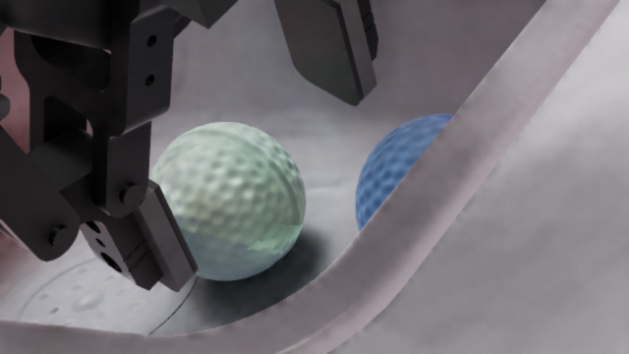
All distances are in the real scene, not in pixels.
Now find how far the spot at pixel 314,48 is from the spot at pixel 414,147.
About 45 millimeters.
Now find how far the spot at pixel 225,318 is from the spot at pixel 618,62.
About 134 millimeters.
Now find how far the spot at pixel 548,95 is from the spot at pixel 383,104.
About 123 millimeters.
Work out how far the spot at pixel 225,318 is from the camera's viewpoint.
About 421 millimeters.
